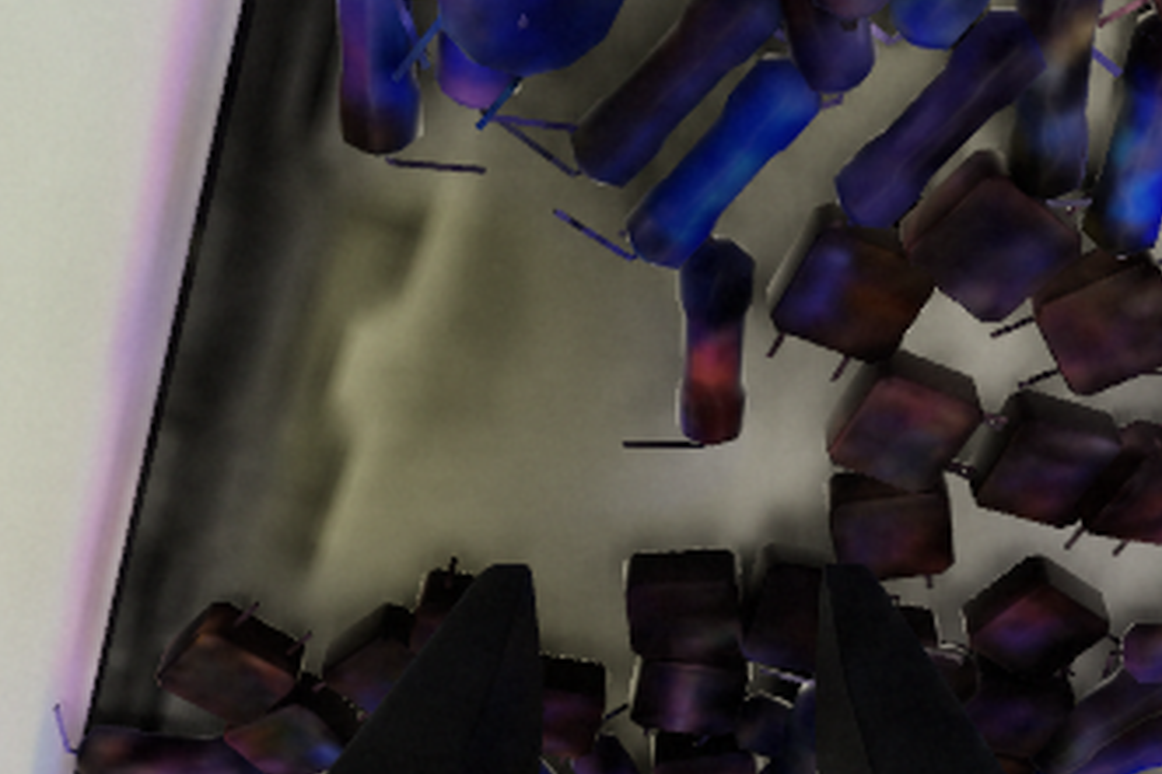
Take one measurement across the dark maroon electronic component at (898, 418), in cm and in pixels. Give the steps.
Real size ≈ 1.0 cm
Opposite edges: (840, 395), (965, 444)
Size in pixels = sqrt((965 - 840)^2 + (444 - 395)^2) = 134 px
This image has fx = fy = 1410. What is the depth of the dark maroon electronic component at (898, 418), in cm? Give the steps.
Depth = focal length * real size / size in pixels = 1410 * 1.0 / 134 = 10.5 cm
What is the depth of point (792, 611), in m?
0.120
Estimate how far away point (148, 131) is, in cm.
9.5
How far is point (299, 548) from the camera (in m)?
0.122
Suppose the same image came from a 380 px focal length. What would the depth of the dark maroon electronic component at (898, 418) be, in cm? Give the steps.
Depth = focal length * real size / size in pixels = 380 * 1.0 / 134 = 2.8 cm
